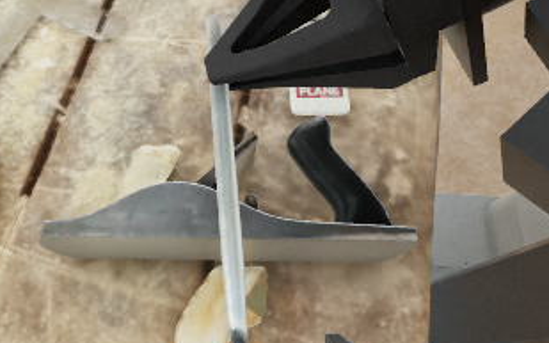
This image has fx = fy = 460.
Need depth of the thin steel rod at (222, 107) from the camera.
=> 19 cm.
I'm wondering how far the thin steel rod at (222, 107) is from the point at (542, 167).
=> 11 cm.
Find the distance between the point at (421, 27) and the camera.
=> 17 cm.
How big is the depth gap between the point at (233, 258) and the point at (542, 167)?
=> 4 cm.
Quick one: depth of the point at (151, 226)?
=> 25 cm.
